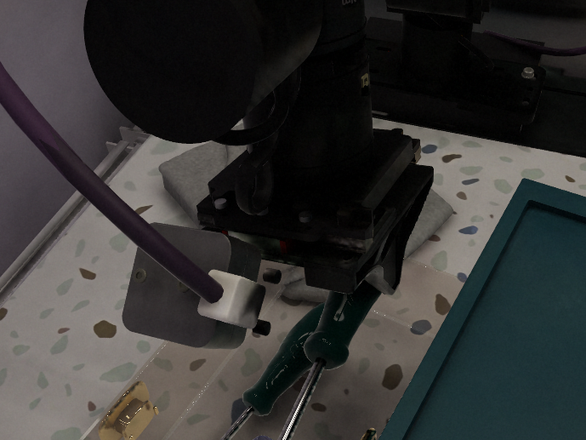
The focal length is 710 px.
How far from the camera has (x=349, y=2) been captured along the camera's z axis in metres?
0.27

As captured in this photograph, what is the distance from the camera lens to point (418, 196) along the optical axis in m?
0.36

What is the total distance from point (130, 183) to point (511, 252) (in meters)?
0.39

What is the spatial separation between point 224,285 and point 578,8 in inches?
27.21

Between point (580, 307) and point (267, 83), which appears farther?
point (580, 307)

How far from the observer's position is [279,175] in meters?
0.30

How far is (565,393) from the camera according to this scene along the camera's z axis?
273mm

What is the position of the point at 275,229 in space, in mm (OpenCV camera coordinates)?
(-7, 4, 287)

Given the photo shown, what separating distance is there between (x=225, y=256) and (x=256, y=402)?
20.0cm

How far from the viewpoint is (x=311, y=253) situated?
0.962ft

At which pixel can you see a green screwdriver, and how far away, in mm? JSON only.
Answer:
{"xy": [334, 345], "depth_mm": 360}

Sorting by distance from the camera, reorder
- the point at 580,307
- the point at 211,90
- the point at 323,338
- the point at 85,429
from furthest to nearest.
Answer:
the point at 85,429 > the point at 323,338 > the point at 580,307 > the point at 211,90

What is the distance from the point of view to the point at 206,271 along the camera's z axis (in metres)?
0.26

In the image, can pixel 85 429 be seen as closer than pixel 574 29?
Yes

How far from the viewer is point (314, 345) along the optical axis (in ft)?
1.19

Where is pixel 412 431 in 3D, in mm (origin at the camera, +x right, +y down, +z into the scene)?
(45, 80, 266)

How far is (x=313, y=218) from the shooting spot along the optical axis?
291mm

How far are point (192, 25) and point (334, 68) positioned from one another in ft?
0.31
